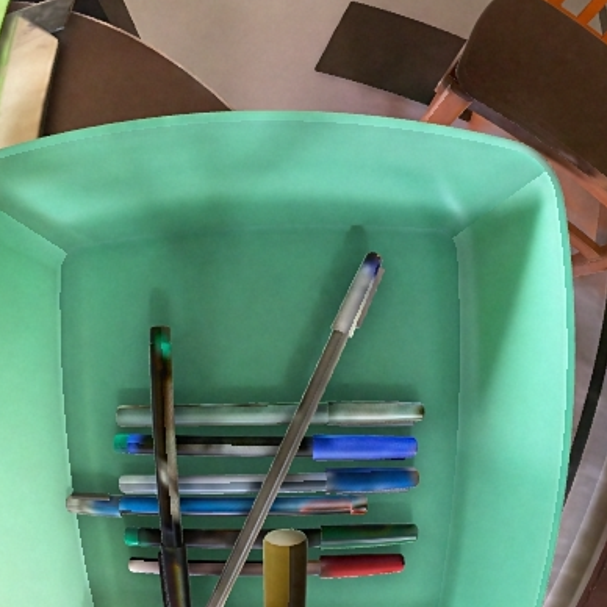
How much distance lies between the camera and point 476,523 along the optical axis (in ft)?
0.568

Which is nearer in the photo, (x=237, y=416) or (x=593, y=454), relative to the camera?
(x=237, y=416)

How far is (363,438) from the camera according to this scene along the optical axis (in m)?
0.183

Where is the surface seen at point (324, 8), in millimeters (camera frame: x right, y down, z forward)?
(70, -835, 1029)

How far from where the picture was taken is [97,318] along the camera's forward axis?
7.49 inches

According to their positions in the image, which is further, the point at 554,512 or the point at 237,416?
the point at 237,416

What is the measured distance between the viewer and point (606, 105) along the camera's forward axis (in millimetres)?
519

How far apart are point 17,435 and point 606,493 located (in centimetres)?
127.7

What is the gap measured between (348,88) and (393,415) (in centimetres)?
101.2

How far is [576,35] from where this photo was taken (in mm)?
536

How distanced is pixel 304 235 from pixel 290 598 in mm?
159

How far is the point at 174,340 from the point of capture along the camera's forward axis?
192 mm

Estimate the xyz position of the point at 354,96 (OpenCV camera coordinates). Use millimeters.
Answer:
(128, -522, 999)

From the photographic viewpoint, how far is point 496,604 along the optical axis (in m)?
0.149

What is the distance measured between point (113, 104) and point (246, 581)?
0.267 m

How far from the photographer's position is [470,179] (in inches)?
6.70

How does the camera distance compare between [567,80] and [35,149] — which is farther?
[567,80]
